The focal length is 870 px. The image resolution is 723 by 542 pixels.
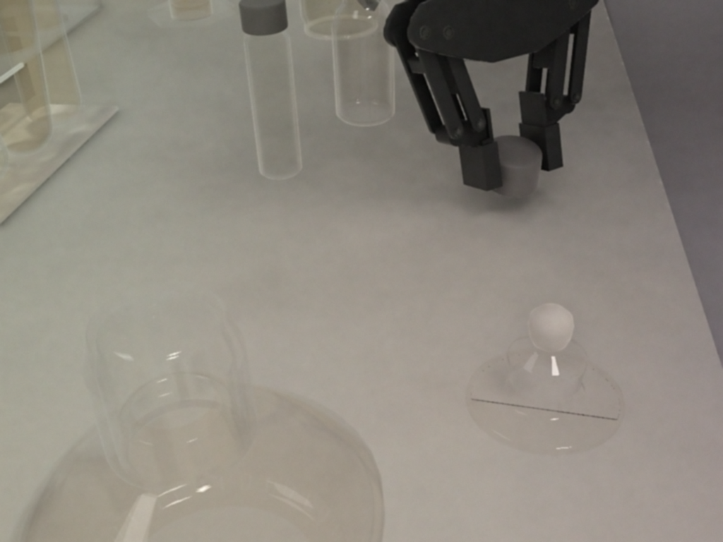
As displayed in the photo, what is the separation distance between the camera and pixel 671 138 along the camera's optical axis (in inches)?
17.25

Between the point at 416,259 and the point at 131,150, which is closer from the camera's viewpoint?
the point at 416,259

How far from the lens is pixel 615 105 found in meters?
0.466

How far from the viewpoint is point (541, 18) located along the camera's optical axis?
13.66 inches

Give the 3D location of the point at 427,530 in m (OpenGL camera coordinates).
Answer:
(0.018, -0.071, -0.237)

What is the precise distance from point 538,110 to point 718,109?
0.154 m

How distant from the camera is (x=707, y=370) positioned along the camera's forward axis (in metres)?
0.285

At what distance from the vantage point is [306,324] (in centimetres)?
31.7

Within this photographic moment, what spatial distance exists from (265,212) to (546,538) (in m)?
0.206

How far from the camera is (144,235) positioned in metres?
0.377

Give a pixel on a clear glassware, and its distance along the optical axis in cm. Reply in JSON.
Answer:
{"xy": [195, 427], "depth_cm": 17.4}

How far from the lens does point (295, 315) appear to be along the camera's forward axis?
0.322m

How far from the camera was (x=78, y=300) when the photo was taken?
338mm

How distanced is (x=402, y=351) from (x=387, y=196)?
0.112 meters

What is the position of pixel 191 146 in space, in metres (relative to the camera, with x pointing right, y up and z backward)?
(-0.088, 0.064, -0.451)

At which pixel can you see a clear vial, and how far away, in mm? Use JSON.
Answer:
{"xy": [267, 112], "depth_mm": 391}

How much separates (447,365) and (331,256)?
83mm

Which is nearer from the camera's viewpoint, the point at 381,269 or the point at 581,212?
the point at 381,269

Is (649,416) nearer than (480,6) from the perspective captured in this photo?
Yes
